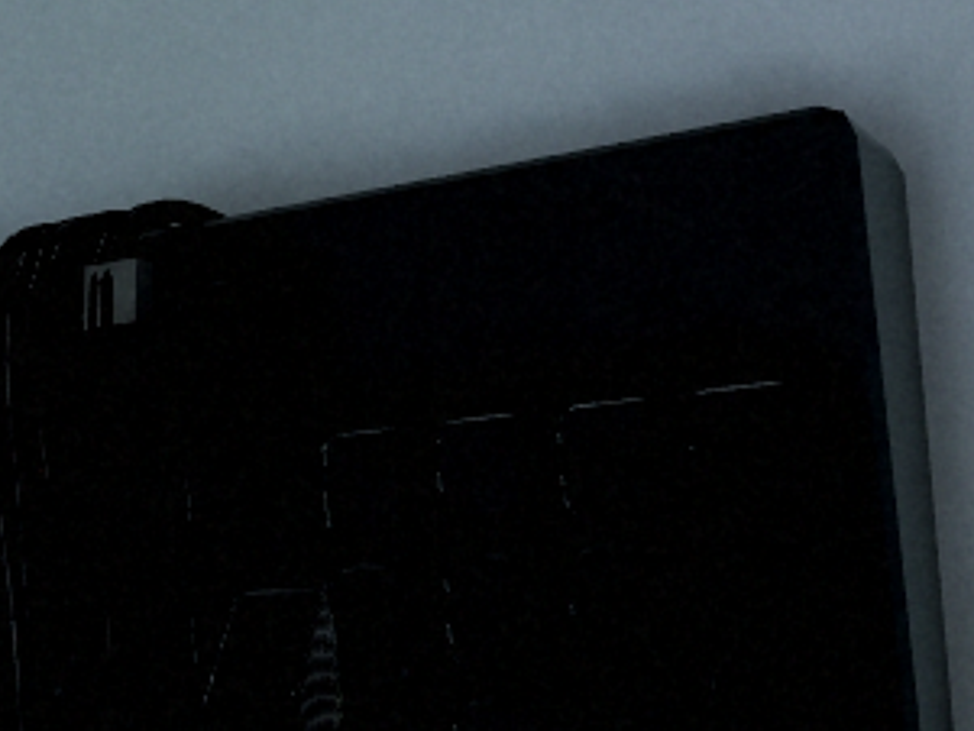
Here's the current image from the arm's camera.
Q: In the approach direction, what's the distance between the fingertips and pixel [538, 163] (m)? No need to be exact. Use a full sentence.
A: Only counting the approach direction, pixel [538, 163] is forward of the fingertip plane by 0.08 m.
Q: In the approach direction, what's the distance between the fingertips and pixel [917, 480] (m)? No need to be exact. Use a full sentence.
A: Only counting the approach direction, pixel [917, 480] is forward of the fingertip plane by 0.05 m.
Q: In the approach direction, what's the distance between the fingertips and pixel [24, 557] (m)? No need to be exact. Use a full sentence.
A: Only counting the approach direction, pixel [24, 557] is forward of the fingertip plane by 0.07 m.
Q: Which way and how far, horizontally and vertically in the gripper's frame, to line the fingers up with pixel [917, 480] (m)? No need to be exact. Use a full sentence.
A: To line the gripper up with pixel [917, 480] in its own frame, it should move 0.04 m to the right and 0.02 m down.
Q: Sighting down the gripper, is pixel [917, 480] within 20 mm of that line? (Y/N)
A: N
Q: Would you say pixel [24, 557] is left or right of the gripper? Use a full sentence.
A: Aligning the TCP with pixel [24, 557] requires a shift to the left.
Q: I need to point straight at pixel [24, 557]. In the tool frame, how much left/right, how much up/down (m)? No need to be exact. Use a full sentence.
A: The alignment correction needed for pixel [24, 557] in gripper coordinates is 0.09 m to the left and 0.05 m down.
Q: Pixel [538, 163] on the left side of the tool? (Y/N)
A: Y
